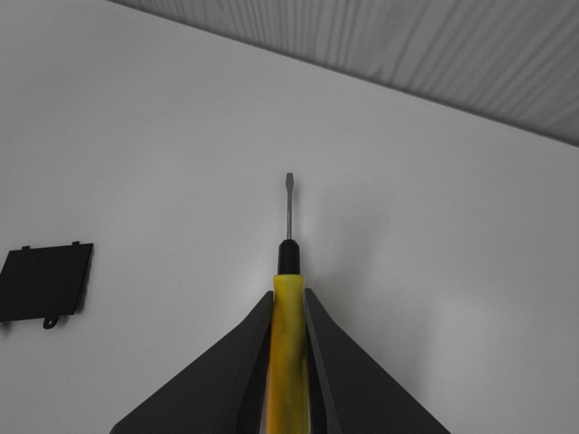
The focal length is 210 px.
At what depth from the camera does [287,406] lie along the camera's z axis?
8.5 centimetres

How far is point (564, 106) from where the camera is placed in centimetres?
14.7

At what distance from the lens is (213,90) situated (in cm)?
18.9

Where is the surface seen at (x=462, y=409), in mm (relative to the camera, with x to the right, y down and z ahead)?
(95, 106, 113)

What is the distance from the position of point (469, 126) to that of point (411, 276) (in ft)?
0.449

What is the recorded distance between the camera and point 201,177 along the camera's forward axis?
16.2cm

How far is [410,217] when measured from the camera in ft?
0.484

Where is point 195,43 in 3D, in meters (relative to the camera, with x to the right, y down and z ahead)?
(-0.095, -0.176, 0.209)

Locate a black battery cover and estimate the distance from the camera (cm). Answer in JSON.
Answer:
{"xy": [60, 270], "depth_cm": 13.8}

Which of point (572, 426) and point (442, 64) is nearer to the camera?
point (572, 426)

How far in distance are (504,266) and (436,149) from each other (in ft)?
0.310

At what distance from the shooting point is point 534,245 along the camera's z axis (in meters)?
0.139

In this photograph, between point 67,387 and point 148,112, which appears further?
point 148,112

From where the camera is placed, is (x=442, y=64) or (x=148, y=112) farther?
(x=148, y=112)

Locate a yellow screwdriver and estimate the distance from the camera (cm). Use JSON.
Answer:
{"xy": [286, 398], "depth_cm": 8.6}

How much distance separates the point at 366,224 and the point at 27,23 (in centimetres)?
41.3

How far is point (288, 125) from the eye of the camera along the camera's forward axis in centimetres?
17.5

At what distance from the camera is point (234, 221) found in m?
0.150

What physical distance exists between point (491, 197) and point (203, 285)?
8.42 inches
